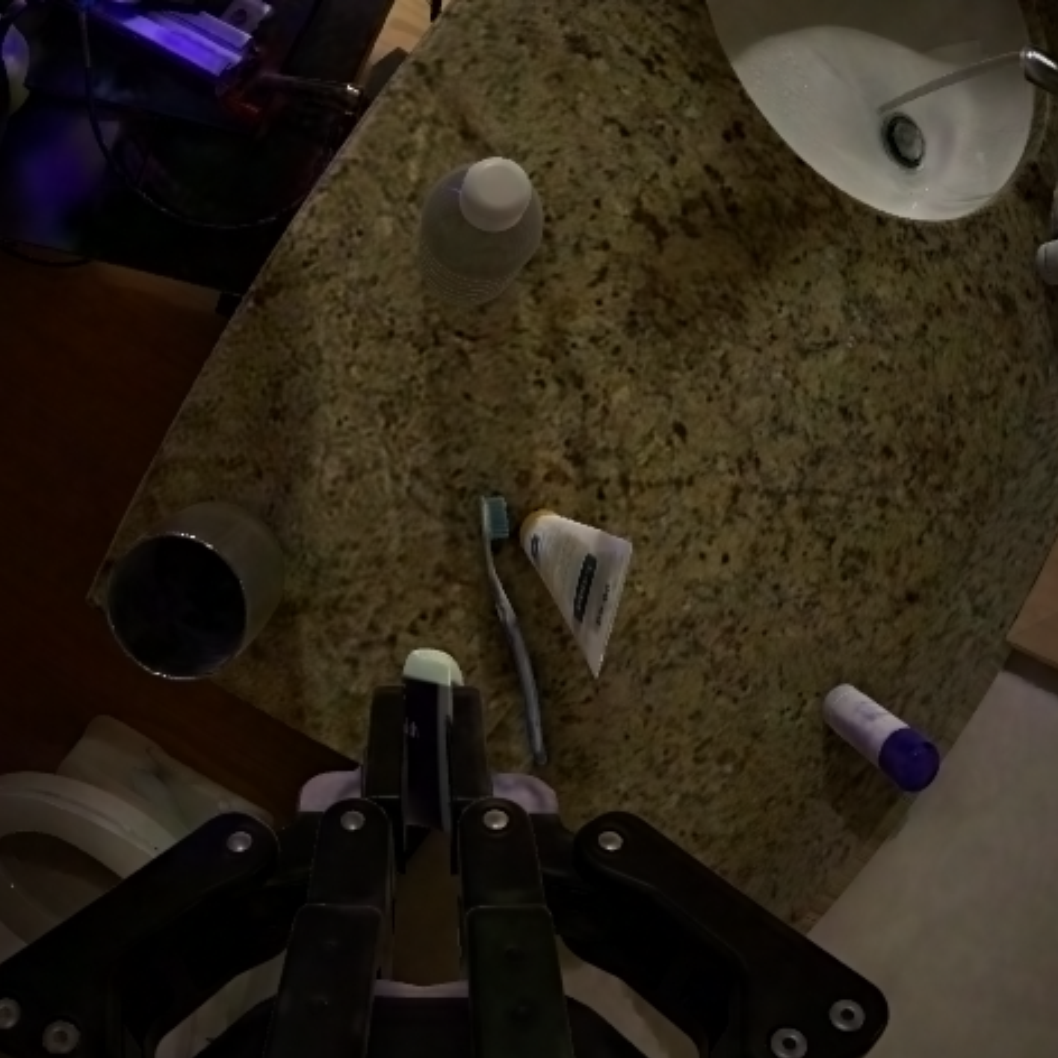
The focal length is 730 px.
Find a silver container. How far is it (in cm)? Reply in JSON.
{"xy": [160, 615], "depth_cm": 41.7}
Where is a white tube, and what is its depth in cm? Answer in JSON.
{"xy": [565, 557], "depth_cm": 35.9}
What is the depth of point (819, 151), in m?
0.543
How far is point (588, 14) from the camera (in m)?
0.394
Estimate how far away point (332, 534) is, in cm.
45.5
